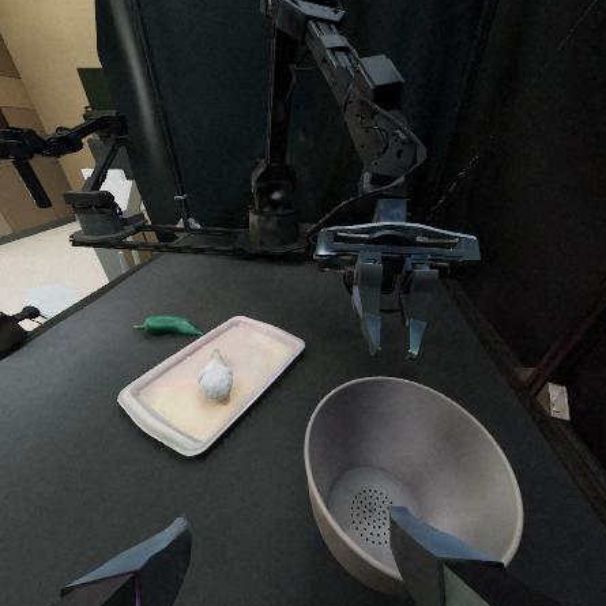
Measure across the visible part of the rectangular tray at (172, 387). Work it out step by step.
Actual size ≈ 21.9 cm
Edge pixels: (149, 434), (261, 322)
Apparent size = sqrt((261 - 149)^2 + (434 - 322)^2) = 158 px
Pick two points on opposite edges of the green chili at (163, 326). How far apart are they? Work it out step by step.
Actual size ≈ 9.2 cm
Edge pixels: (133, 326), (193, 326)
Apparent size = 193 - 133 = 60 px
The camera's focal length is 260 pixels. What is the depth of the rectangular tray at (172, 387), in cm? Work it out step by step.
Distance from the camera = focal length * actual size / apparent size = 260 * 21.9 / 158 = 36.0 cm
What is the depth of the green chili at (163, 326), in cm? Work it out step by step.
Distance from the camera = focal length * actual size / apparent size = 260 * 9.2 / 60 = 39.9 cm
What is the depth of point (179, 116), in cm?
73.2
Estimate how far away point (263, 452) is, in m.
0.273
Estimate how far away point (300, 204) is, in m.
0.887
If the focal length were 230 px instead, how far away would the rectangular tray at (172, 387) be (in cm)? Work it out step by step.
Distance from the camera = focal length * actual size / apparent size = 230 * 21.9 / 158 = 31.9 cm
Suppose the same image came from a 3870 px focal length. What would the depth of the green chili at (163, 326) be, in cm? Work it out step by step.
Distance from the camera = focal length * actual size / apparent size = 3870 * 9.2 / 60 = 593.4 cm
